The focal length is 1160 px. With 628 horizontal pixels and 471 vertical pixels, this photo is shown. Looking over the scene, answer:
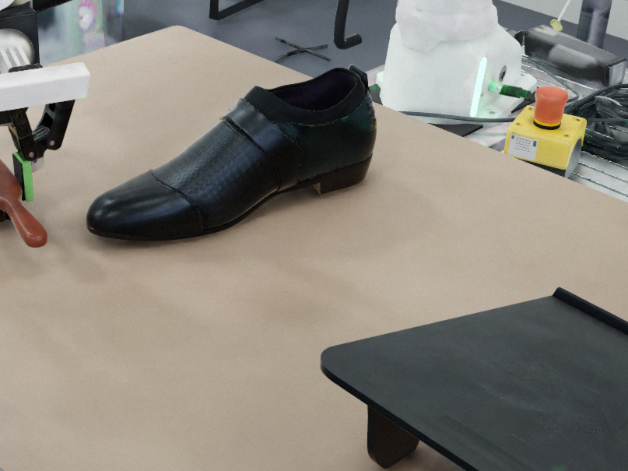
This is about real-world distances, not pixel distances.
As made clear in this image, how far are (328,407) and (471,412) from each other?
0.632 feet

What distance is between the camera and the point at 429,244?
0.960 meters

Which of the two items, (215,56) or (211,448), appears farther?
(215,56)

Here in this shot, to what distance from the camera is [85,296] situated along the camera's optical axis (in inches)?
34.09

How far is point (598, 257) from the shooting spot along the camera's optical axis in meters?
0.959

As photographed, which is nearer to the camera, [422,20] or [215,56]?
[215,56]

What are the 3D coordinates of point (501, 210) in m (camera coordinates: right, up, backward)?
(0.164, 0.022, -1.018)

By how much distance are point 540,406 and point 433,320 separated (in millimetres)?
249

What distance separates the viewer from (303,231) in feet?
3.172

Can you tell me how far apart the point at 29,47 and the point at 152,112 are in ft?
1.047

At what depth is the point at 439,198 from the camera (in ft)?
3.382

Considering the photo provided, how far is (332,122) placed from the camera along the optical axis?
3.199 ft

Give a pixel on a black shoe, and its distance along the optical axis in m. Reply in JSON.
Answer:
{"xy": [198, 198], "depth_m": 0.928}

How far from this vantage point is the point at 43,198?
98.9cm

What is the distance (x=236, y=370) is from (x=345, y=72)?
331mm

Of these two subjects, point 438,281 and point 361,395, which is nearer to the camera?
point 361,395

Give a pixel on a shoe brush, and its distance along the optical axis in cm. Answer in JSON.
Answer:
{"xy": [5, 191], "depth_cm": 92.0}

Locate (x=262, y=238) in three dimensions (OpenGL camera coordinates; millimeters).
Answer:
(-42, -3, -953)

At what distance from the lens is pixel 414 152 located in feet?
3.633
